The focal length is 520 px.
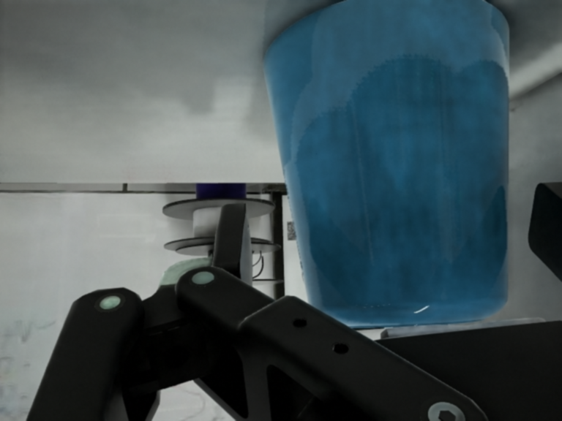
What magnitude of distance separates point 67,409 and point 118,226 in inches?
42.65

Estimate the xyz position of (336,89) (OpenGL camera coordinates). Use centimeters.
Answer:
(1.4, 3.2, -13.6)

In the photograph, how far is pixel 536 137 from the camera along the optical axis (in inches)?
8.11

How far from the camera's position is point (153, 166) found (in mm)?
281

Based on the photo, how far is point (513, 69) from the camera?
0.187m

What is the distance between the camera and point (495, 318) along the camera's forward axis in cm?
23.3

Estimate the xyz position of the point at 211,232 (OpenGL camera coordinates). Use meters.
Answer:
(-0.122, -0.039, -0.911)

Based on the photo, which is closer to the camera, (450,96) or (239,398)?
(239,398)

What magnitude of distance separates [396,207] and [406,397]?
6.5cm

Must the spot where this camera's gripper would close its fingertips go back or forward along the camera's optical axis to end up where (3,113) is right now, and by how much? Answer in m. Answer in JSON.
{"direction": "forward", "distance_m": 0.032}

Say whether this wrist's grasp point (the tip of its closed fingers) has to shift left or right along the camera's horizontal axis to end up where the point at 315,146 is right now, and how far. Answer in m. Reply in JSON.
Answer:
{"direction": "left", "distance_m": 0.023}

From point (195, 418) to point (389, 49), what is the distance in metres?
1.081

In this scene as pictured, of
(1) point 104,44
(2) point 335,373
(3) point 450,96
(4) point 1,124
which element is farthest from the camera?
(4) point 1,124

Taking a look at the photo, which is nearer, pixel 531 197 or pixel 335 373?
pixel 335 373

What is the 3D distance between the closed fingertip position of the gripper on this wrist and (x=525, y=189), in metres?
0.083

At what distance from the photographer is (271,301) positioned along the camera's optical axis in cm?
9.9

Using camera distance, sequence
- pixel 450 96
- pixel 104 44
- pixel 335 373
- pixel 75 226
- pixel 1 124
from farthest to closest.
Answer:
pixel 75 226 > pixel 1 124 > pixel 104 44 > pixel 450 96 > pixel 335 373

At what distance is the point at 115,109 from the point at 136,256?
954mm

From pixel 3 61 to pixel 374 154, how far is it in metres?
0.116

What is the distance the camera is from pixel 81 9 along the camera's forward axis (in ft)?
0.436

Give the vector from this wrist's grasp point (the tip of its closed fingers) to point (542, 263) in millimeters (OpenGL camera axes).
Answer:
(71, -23, -38)

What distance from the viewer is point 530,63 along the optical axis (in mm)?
183

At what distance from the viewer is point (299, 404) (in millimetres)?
97

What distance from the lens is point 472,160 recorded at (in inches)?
5.20

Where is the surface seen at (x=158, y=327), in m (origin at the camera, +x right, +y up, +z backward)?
(-0.024, -0.023, -0.103)

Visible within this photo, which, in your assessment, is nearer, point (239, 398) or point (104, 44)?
point (239, 398)
